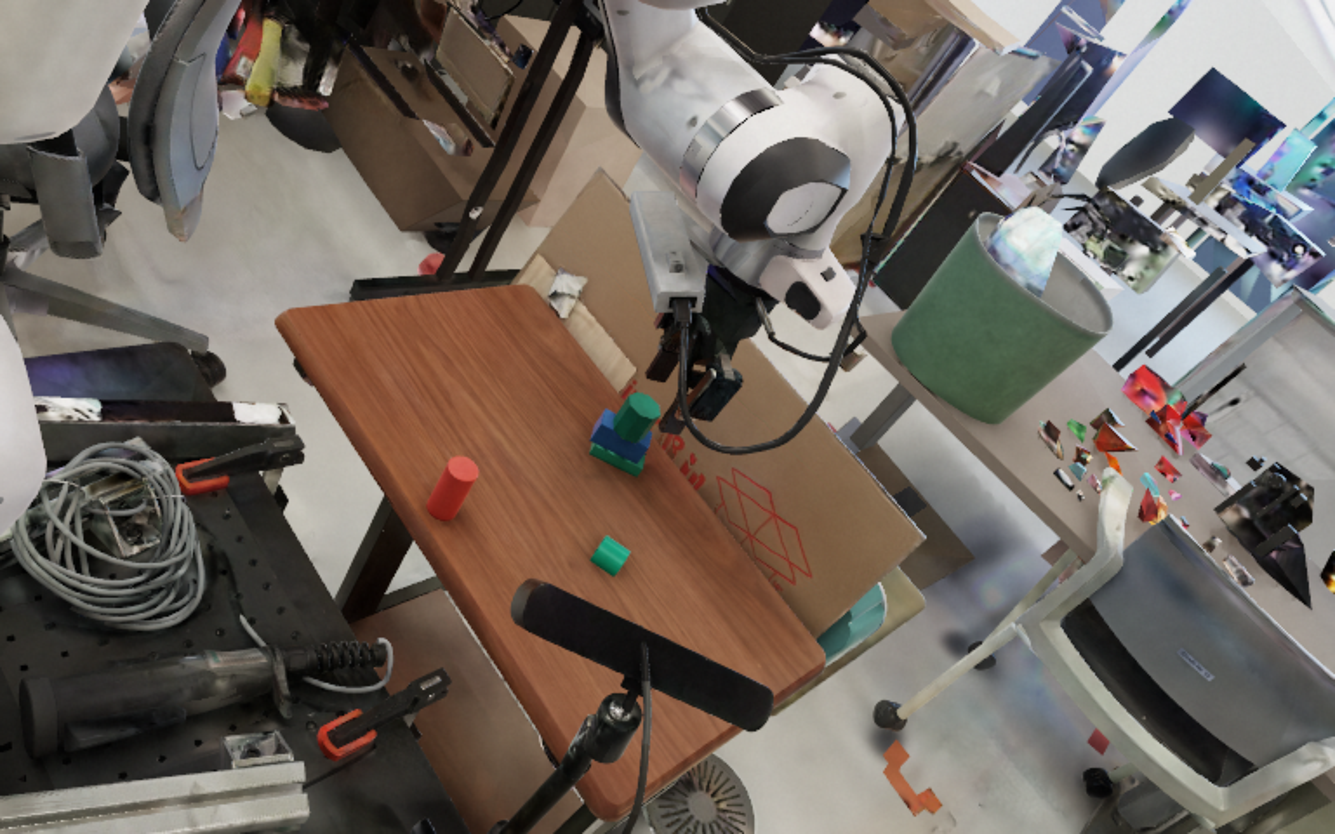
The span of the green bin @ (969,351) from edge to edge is 43 cm.
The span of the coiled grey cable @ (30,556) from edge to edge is 14 cm.
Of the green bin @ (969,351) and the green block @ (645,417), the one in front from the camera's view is the green block.
